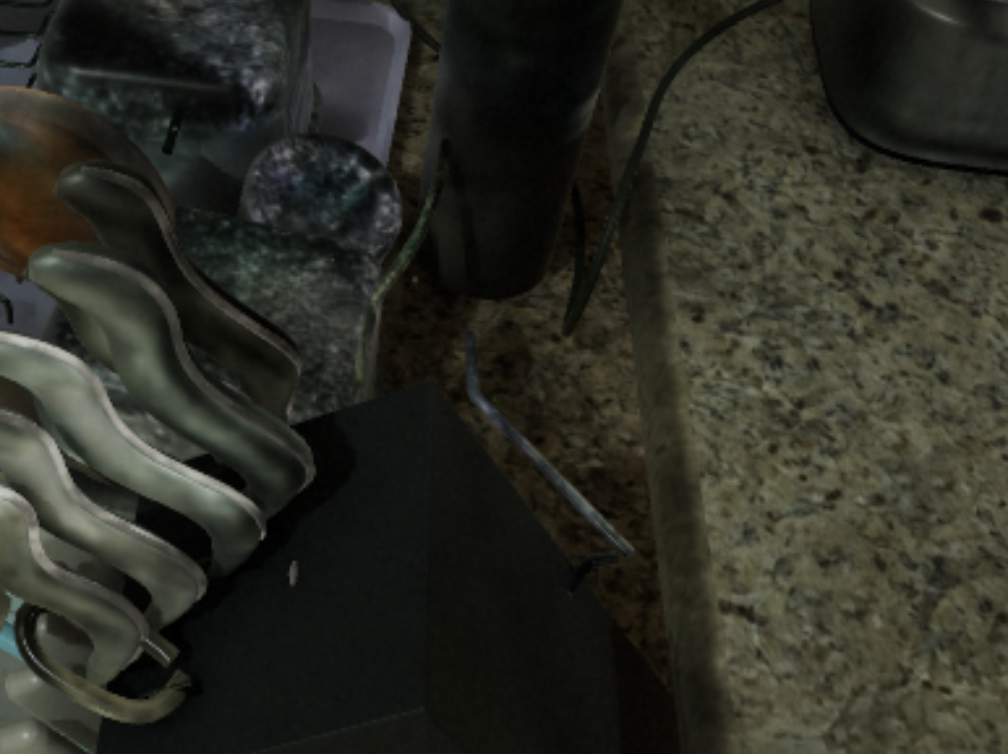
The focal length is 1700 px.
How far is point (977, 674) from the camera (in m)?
0.645
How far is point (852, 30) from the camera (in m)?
0.850
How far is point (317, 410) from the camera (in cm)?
72.0
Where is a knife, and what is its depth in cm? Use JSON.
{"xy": [87, 418], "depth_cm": 49.3}
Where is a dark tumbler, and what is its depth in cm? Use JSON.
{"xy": [518, 160], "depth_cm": 82.5}
